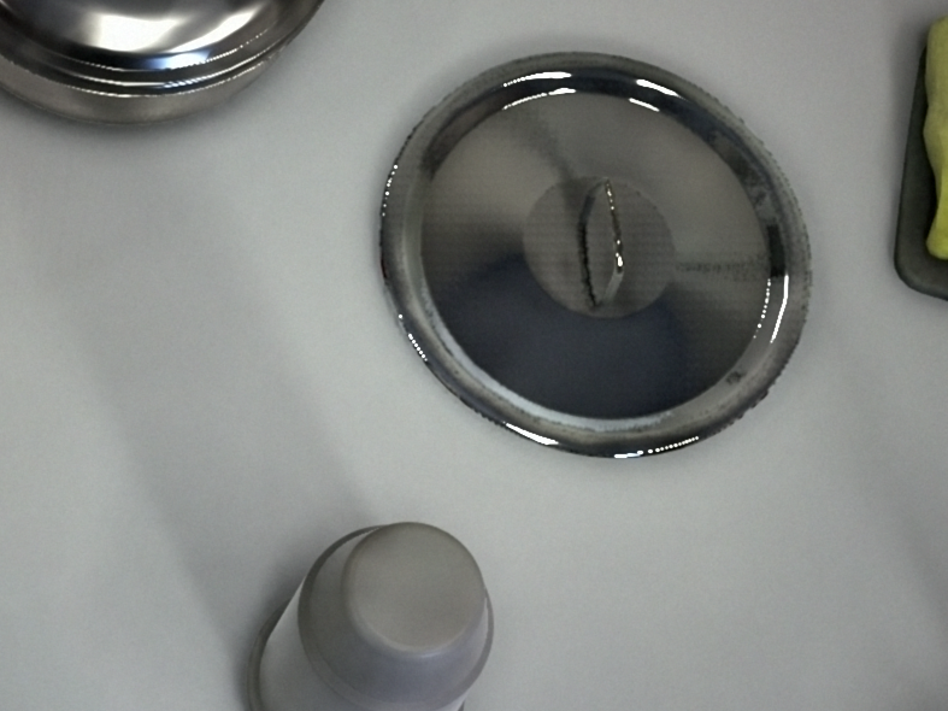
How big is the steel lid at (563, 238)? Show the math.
Actual size ≈ 10.0 cm
Opposite edges: (396, 155), (794, 354)
Size in the image = √((794 − 396)² + (354 − 155)²) = 445 px
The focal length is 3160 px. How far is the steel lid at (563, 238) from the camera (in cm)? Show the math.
Depth = focal length × actual size ÷ size in the image = 3160 × 10.0 ÷ 445 = 71.0 cm
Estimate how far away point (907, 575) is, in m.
0.70
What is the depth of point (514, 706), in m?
0.67
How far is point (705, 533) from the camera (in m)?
0.69
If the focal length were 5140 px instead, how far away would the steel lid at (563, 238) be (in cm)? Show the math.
Depth = focal length × actual size ÷ size in the image = 5140 × 10.0 ÷ 445 = 115.5 cm
